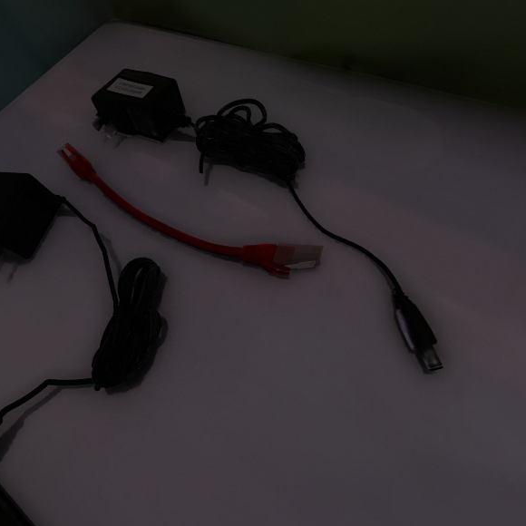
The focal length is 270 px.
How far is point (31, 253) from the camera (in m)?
0.176
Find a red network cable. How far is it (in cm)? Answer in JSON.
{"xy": [205, 246], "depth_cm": 15.7}
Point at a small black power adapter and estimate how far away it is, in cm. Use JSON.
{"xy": [9, 210], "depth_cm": 16.0}
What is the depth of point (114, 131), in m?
0.202
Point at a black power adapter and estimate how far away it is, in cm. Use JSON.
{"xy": [142, 114], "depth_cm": 18.8}
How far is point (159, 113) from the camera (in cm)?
19.0
